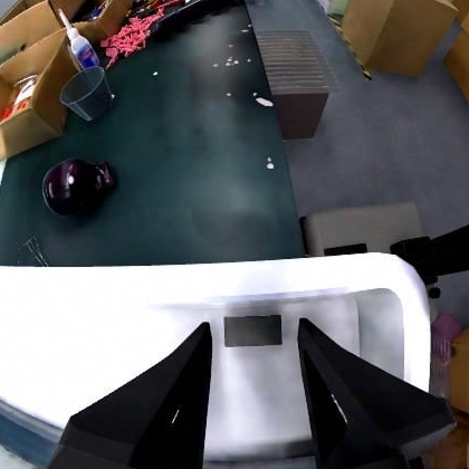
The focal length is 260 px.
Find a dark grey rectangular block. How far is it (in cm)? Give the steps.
Pixel: (248, 331)
Edge pixels: (224, 331), (281, 329)
Size in the image = sqrt((281 - 224)^2 + (331 - 329)^2) = 57 px
Actual size: about 2.8 cm
Distance from the camera = focal length * actual size / size in the image = 260 * 2.8 / 57 = 12.8 cm
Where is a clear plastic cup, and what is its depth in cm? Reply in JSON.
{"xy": [88, 97], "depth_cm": 22.3}
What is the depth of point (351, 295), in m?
0.120
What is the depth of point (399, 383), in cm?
4.8
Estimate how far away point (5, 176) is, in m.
0.253
